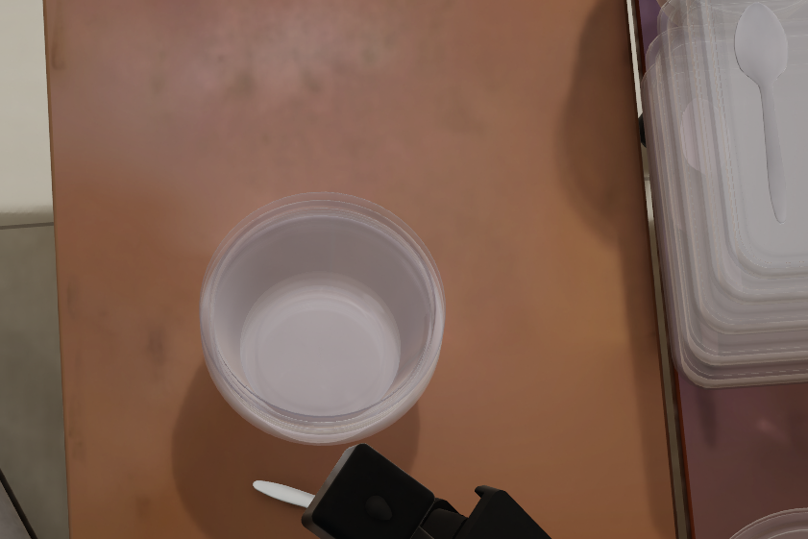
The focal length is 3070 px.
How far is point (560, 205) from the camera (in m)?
1.58
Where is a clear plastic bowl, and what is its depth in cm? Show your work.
Location: (355, 274)
Endpoints: (199, 309), (445, 309)
Size in the image = 445 - 199 = 246 px
Real size ≈ 11.7 cm
Distance from the camera = focal length · real size / size in the image = 3070 · 11.7 / 246 = 146.0 cm
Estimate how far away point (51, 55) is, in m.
1.61
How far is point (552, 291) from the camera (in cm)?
156.8
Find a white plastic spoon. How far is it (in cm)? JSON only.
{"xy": [279, 489], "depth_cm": 153.0}
